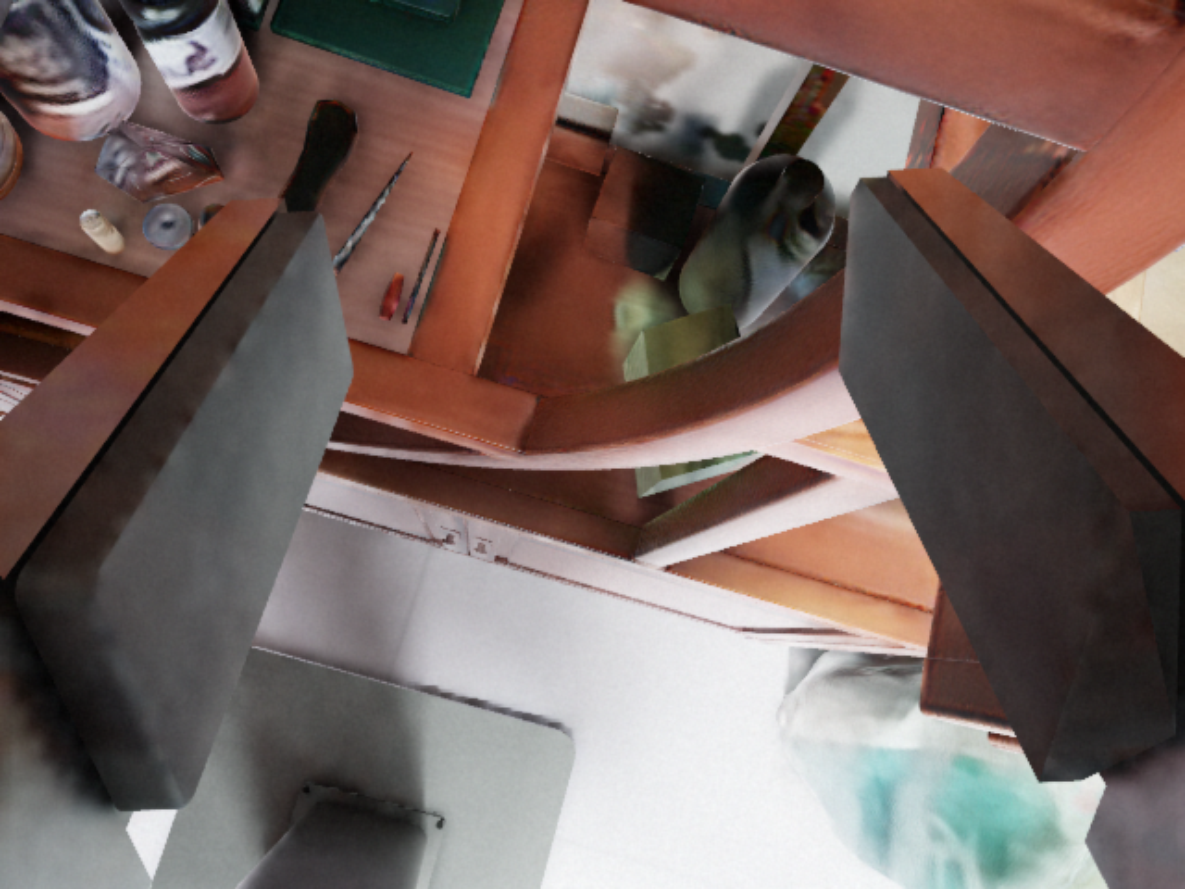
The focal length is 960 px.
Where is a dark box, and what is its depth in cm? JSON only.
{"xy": [630, 225], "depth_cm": 76.9}
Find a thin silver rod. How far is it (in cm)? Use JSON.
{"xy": [337, 269], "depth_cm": 46.9}
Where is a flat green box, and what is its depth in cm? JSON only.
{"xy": [452, 65], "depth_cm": 49.3}
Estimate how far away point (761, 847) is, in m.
1.35
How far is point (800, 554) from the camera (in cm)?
81.2
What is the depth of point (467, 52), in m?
0.49
